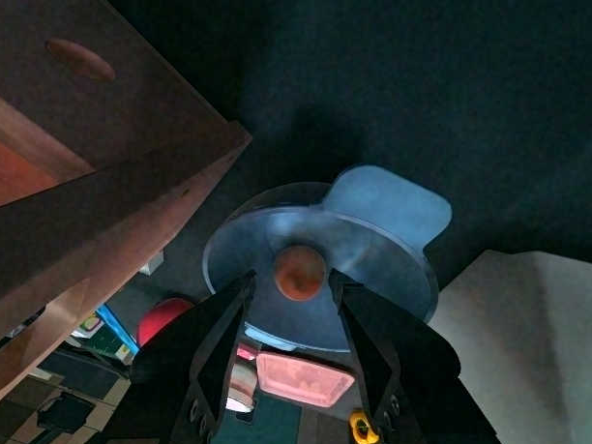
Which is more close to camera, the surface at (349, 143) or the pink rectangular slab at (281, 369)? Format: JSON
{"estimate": "surface at (349, 143)"}
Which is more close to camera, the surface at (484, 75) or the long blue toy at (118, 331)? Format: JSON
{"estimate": "surface at (484, 75)"}
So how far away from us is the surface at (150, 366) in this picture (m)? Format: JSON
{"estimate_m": 0.059}
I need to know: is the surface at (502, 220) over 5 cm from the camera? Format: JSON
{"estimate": true}
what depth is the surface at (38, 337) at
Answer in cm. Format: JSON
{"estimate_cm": 8.2}
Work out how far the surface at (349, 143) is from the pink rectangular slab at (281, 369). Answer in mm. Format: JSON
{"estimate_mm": 378}
